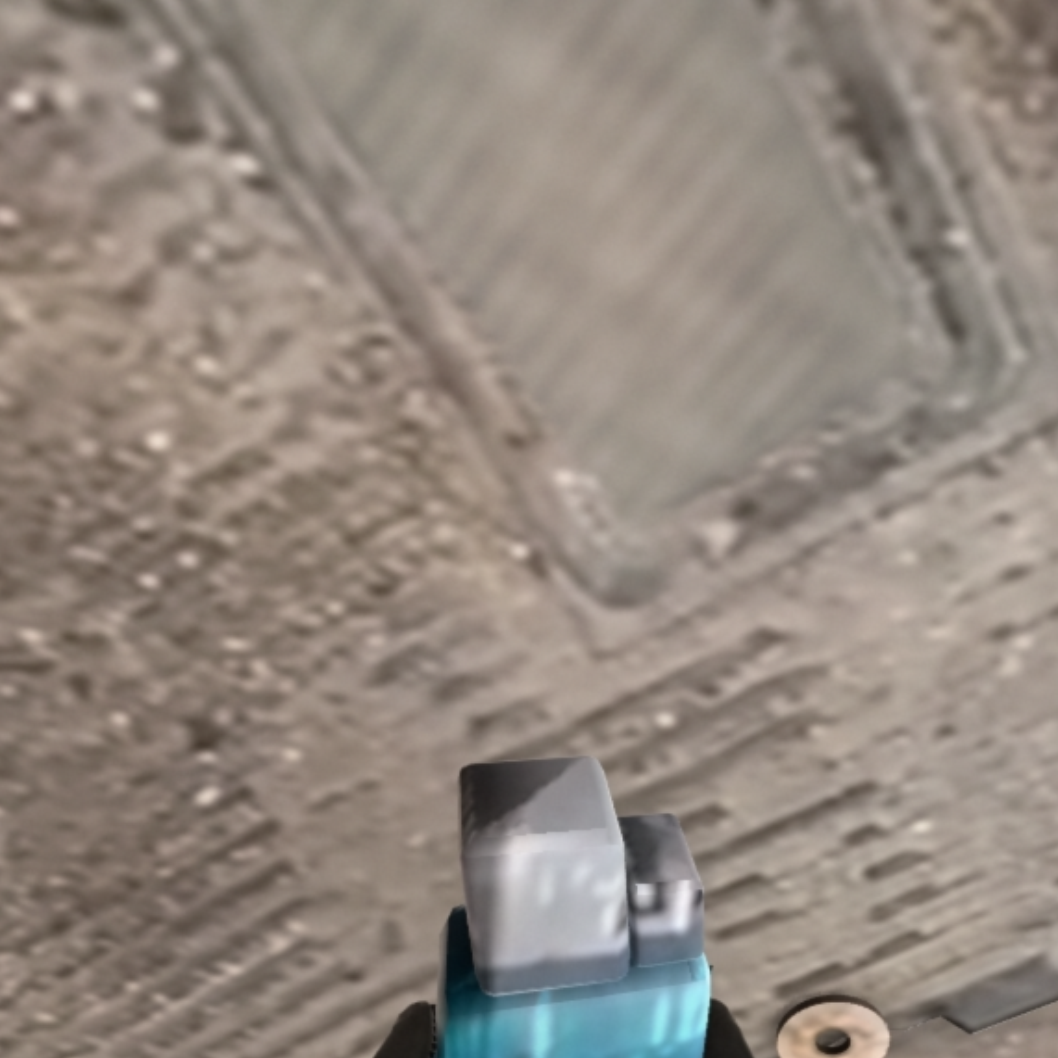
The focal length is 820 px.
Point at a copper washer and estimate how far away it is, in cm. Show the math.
Pixel: (806, 1053)
Edge pixels: (776, 1037), (889, 1037)
Size in pixels = 889 − 776 = 113 px
True size ≈ 1.8 cm
Distance from the camera = focal length × true size ÷ size in pixels = 820 × 1.8 ÷ 113 = 13.1 cm
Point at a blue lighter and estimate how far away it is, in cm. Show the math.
Pixel: (616, 966)
Edge pixels: (435, 1003), (709, 1003)
Size in pixels = 709 − 435 = 274 px
True size ≈ 2.3 cm
Distance from the camera = focal length × true size ÷ size in pixels = 820 × 2.3 ÷ 274 = 6.9 cm
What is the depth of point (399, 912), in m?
0.131
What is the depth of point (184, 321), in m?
0.098
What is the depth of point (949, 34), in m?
0.086
